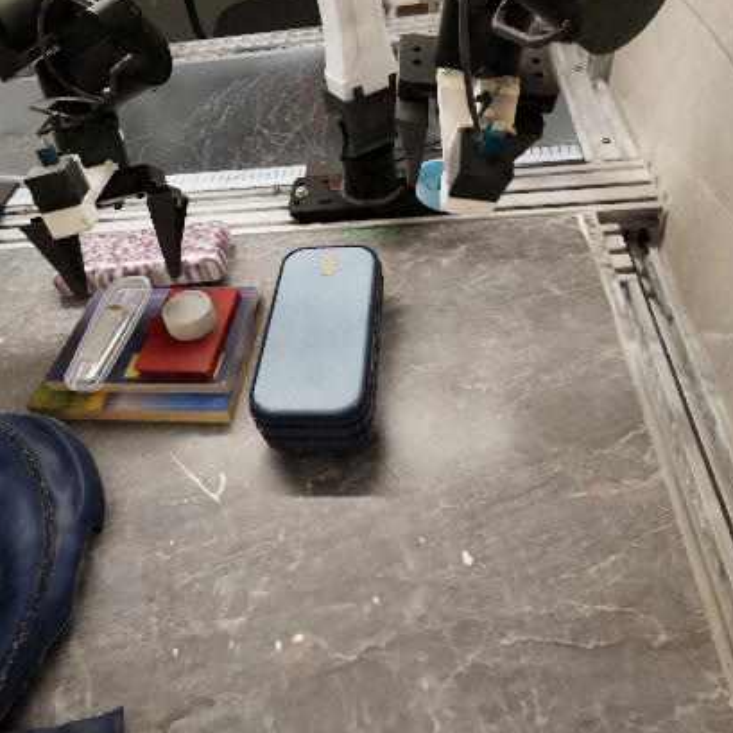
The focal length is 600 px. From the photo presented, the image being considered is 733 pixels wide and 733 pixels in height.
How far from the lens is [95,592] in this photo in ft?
1.530

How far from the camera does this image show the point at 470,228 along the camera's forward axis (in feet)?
2.180

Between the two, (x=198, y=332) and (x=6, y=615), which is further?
(x=198, y=332)

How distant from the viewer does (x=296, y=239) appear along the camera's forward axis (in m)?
0.689

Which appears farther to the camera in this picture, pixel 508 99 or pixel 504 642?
pixel 504 642

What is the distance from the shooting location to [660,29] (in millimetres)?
631

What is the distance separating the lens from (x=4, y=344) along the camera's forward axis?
2.097ft

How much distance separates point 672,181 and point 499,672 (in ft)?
1.679

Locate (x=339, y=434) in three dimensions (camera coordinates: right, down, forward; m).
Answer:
(-0.022, 0.052, 0.487)

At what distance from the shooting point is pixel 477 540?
0.458 meters

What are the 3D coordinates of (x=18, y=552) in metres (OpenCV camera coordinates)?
(-0.256, 0.135, 0.449)

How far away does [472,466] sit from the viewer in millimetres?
493

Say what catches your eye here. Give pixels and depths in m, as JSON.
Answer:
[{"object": "blue pencil case", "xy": [287, 393], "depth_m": 0.484}, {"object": "clear plastic case", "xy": [135, 296], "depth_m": 0.596}, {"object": "white cylinder", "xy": [198, 321], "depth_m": 0.536}, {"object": "red notebook", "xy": [185, 357], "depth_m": 0.543}, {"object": "dark blue book", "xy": [122, 373], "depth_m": 0.556}]

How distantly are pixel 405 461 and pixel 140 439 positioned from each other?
0.240 meters

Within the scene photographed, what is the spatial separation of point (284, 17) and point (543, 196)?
1505 millimetres

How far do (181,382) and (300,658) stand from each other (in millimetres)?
247

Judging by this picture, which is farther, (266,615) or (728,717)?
(266,615)

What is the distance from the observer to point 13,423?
1.712 feet
